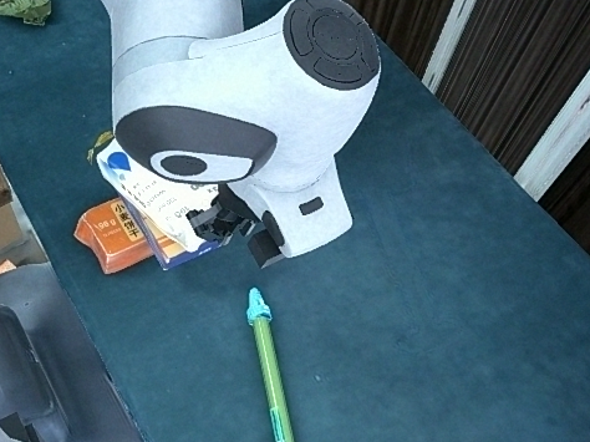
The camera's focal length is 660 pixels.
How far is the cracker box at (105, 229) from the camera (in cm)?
94.1
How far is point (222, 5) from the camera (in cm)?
44.9
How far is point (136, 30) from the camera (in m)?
0.438
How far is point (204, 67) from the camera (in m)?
0.418
